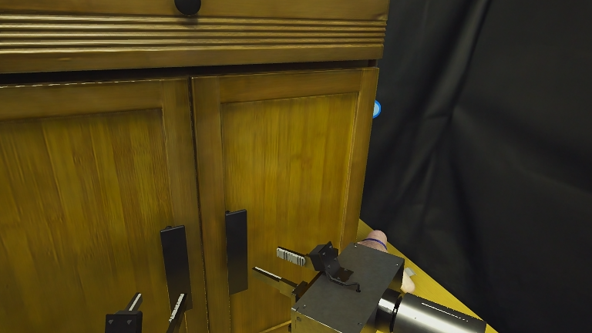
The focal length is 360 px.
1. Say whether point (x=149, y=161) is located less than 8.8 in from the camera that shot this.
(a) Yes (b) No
b
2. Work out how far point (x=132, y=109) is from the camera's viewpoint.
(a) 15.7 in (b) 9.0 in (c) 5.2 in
a
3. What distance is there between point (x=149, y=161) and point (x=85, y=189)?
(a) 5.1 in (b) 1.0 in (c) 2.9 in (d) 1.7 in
c
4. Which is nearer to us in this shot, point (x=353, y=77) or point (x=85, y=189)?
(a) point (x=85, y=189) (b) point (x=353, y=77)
a
